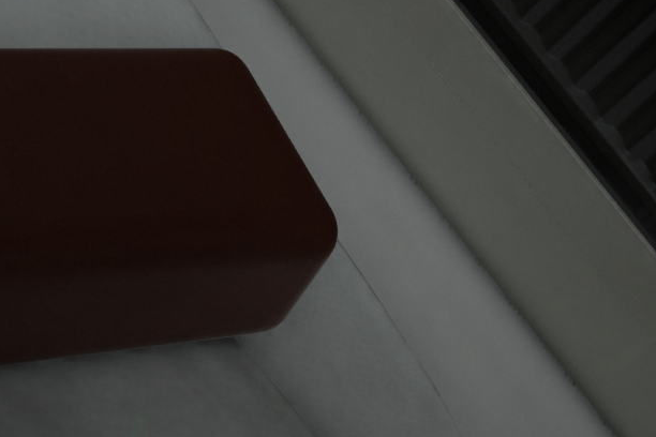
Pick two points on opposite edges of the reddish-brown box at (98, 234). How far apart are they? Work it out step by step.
Real span ≈ 5.8 cm
Opposite edges: (98, 48), (98, 353)
Span in pixels = 353 - 48 = 305 px
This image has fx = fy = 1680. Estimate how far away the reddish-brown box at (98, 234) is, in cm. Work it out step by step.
Distance from the camera = focal length · real span / span in pixels = 1680 · 5.8 / 305 = 31.9 cm
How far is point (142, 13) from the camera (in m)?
0.387
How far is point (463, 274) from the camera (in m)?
0.464
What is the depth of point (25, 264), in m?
0.279
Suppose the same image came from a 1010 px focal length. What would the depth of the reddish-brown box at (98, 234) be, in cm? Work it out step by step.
Distance from the camera = focal length · real span / span in pixels = 1010 · 5.8 / 305 = 19.2 cm
